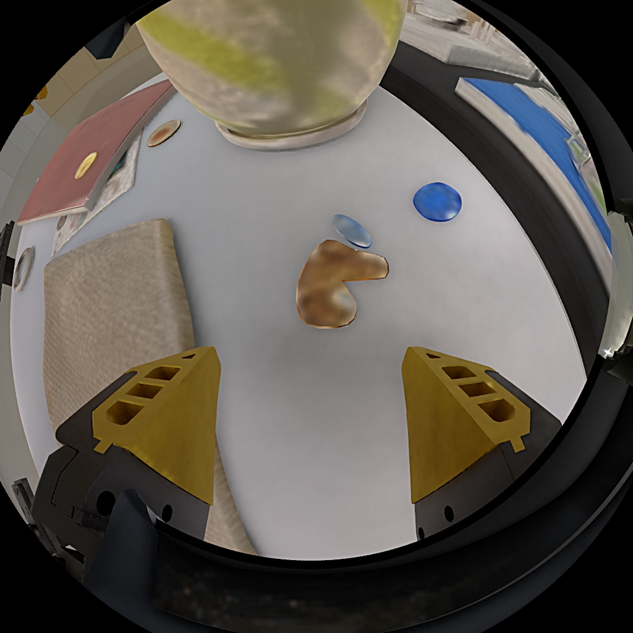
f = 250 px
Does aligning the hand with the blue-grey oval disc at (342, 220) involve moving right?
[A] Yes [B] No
[A]
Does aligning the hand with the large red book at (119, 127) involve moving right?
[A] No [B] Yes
[A]
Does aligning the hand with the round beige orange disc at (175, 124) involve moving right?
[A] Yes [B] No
[B]
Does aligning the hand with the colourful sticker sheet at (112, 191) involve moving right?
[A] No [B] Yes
[A]
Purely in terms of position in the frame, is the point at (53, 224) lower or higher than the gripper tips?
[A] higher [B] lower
[A]
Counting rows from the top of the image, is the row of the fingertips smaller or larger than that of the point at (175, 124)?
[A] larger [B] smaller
[A]
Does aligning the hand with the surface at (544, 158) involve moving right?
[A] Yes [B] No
[A]
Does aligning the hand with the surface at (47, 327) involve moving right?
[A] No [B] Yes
[A]
